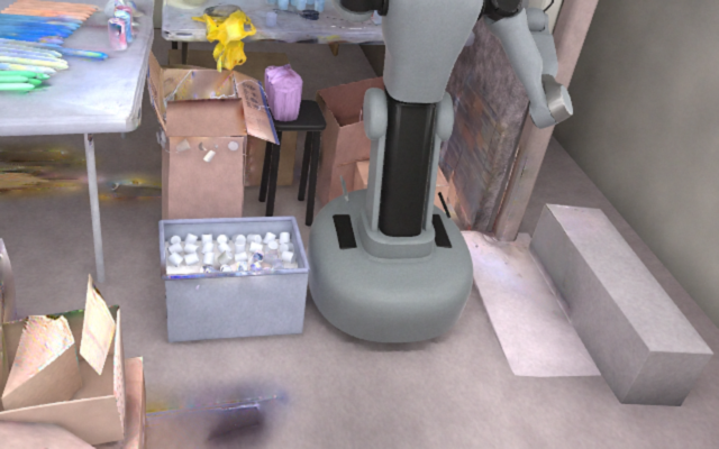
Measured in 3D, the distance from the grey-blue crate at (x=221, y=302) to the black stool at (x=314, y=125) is 0.75m.
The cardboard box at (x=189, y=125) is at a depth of 2.25m.
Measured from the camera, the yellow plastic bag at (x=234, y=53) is 2.56m away.
